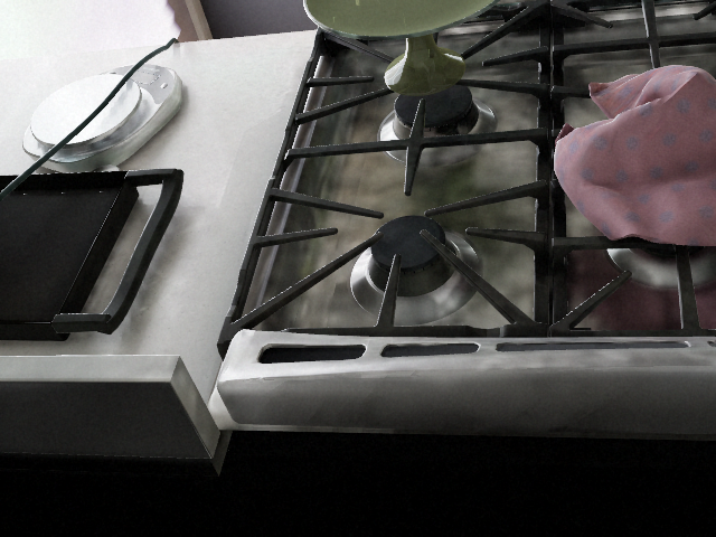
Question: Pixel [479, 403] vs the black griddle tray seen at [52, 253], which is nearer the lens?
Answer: pixel [479, 403]

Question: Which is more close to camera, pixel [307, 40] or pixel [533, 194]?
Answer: pixel [533, 194]

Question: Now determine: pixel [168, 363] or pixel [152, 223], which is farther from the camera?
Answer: pixel [152, 223]

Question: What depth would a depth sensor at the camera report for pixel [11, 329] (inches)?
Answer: about 33.7 in

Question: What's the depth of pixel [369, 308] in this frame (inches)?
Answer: about 33.6 in

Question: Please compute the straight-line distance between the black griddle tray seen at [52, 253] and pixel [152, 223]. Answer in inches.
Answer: about 4.4 in

